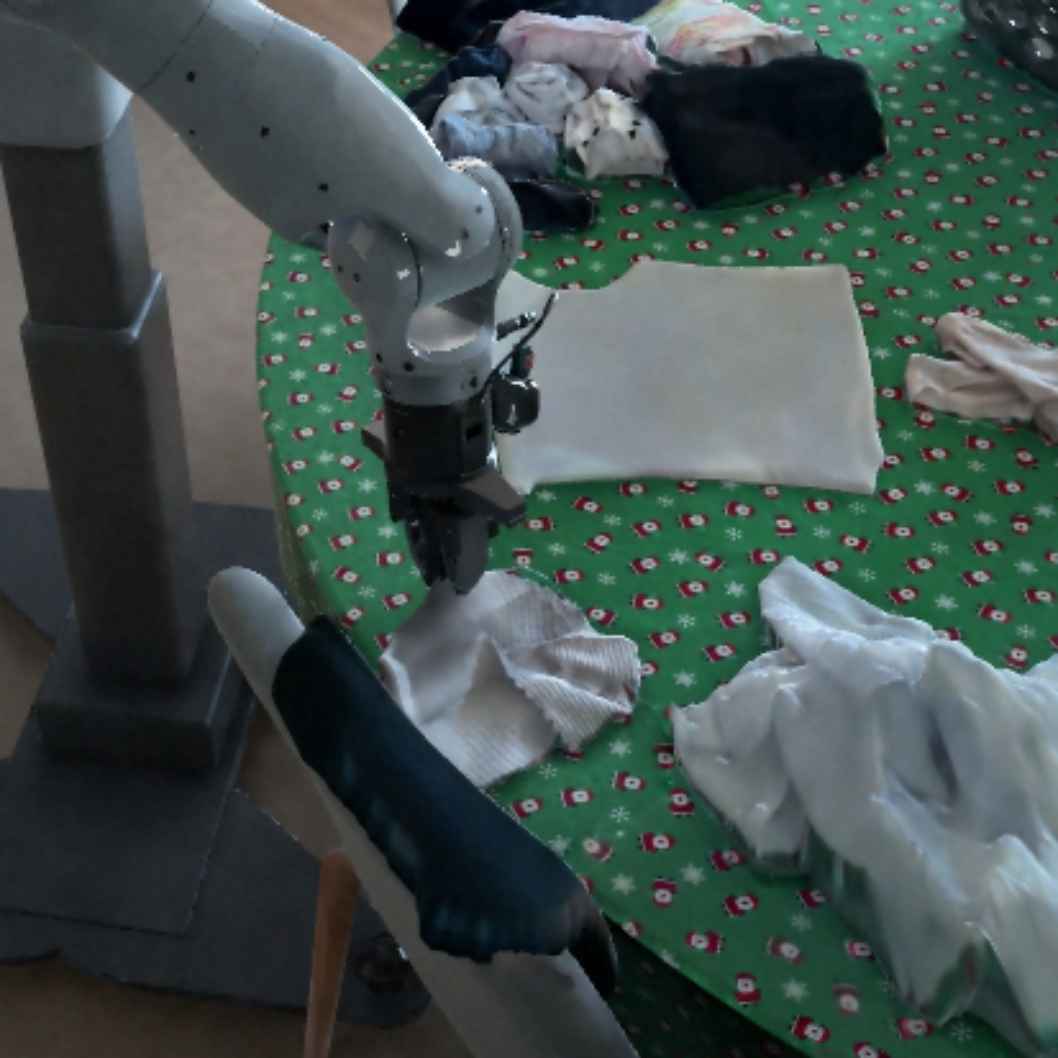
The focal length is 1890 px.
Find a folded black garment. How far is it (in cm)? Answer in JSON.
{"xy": [785, 142], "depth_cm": 165.0}
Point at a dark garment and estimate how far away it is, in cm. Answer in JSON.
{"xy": [349, 731], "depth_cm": 111.3}
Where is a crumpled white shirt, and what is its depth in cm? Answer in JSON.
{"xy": [872, 703], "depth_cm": 111.9}
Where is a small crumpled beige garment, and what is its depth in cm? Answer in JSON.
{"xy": [1025, 393], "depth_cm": 141.3}
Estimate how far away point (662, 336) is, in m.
1.52
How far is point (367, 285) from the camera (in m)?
1.11
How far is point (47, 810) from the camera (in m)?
2.11
